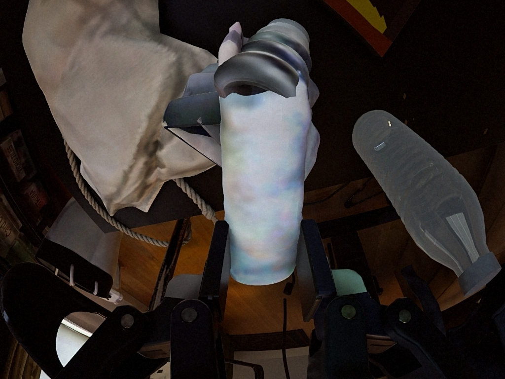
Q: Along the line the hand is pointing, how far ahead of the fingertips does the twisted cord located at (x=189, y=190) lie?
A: 16 cm
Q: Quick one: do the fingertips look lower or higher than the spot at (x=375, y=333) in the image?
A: Higher
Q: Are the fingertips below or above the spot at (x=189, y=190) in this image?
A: Below
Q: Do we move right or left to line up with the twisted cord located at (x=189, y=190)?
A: Left
